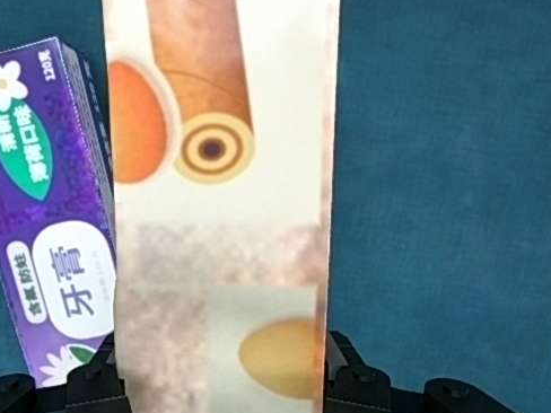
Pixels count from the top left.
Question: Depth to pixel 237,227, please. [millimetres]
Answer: 108 mm.

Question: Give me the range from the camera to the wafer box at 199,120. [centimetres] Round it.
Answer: 10 cm.

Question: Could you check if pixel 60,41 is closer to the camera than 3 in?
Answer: No.

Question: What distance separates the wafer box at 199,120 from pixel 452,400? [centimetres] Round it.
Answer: 8 cm.

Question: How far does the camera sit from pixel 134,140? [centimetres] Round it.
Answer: 10 cm.

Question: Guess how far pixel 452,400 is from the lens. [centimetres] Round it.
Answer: 10 cm.

